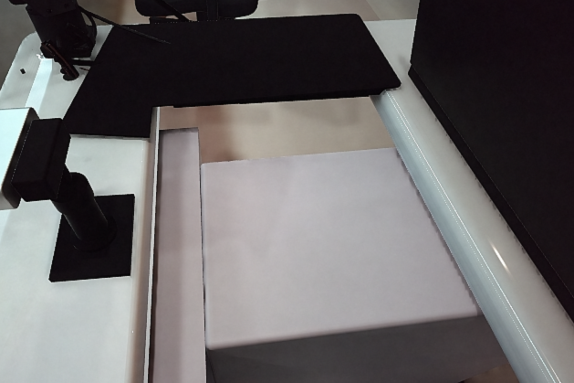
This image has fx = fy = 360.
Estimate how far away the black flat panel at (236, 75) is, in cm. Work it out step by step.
Real span ≈ 39.1 cm
Opposite edges: (81, 84), (392, 67)
Apparent span = sqrt((392 - 81)^2 + (84 - 67)^2) = 311 px
Depth = focal length * real span / apparent span = 360 * 39.1 / 311 = 45.3 cm
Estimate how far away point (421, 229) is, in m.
0.38
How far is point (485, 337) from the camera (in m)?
0.40
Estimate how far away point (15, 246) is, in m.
0.31
